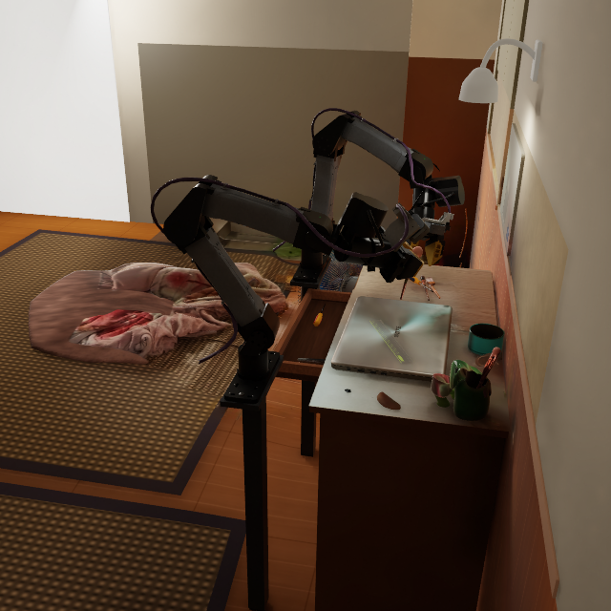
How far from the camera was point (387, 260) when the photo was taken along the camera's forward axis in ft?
4.34

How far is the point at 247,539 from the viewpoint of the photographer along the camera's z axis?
63.80 inches

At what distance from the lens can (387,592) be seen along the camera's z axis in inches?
61.49

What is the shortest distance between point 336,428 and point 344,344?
226 mm

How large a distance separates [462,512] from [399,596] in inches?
11.41

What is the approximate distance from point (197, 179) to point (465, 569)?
3.265ft

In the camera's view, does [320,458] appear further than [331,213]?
No

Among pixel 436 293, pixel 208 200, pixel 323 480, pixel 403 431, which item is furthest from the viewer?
pixel 436 293

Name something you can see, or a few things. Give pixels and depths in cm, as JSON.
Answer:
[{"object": "clear ruler", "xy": [388, 334], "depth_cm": 160.0}, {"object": "silver laptop", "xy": [422, 322], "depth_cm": 166.4}, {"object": "green frog holder", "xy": [476, 399], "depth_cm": 131.0}, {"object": "teal tin can", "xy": [492, 340], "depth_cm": 154.2}]

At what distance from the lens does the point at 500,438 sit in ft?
4.37

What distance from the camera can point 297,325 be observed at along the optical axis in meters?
1.80

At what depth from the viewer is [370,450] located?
1.41 meters

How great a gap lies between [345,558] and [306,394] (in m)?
0.69

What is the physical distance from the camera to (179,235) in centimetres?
128.6

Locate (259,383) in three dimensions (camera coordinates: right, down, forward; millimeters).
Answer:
(-95, 160, 1409)

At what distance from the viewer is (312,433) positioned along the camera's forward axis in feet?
7.29

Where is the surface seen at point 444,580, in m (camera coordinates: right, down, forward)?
(0.306, 0.606, 1.512)

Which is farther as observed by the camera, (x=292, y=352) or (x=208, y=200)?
(x=292, y=352)
